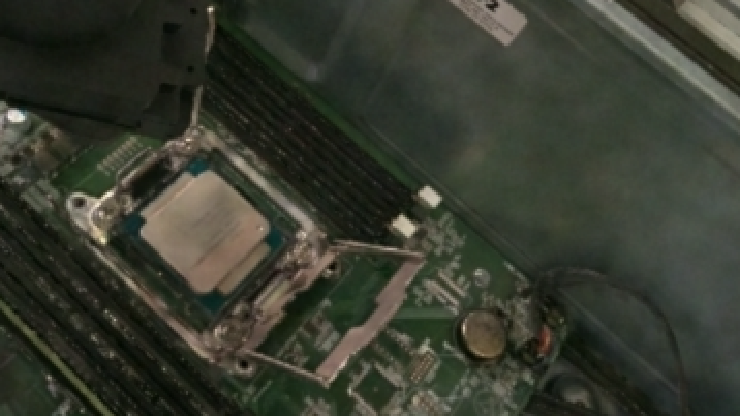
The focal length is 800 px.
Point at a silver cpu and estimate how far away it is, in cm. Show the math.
Pixel: (228, 230)
Endpoints: (162, 190), (249, 278)
Apparent size = √((249 − 162)² + (278 − 190)²) = 124 px
Real size ≈ 5.1 cm
Depth = focal length × real size ÷ apparent size = 800 × 5.1 ÷ 124 = 32.9 cm
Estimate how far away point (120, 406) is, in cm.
29.4
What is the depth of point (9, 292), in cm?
30.6
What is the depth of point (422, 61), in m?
0.328
